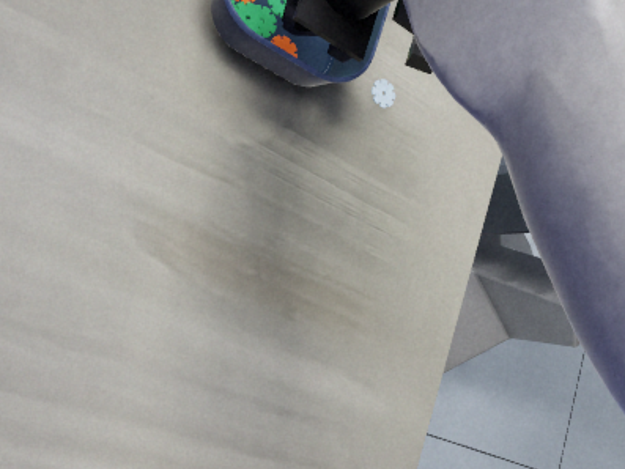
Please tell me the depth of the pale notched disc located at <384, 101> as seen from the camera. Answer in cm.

67.3 cm

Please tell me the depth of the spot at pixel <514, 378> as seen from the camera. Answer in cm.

181.8 cm

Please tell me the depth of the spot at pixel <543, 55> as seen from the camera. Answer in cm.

25.4 cm

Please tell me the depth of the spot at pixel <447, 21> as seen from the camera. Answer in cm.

29.6 cm

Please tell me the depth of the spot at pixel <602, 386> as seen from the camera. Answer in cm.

203.1 cm

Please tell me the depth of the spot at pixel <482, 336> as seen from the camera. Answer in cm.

113.2 cm

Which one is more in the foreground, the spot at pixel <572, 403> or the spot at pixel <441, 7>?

the spot at pixel <441, 7>

